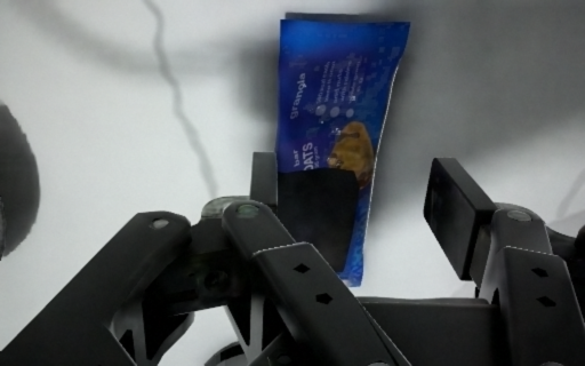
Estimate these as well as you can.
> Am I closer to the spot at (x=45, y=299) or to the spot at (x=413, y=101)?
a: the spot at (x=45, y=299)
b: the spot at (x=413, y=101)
b
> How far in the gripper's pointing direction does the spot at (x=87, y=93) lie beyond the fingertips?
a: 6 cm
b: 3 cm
a
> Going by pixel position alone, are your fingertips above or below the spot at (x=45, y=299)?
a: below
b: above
b
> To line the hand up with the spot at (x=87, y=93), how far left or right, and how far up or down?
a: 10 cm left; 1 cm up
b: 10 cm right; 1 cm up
a
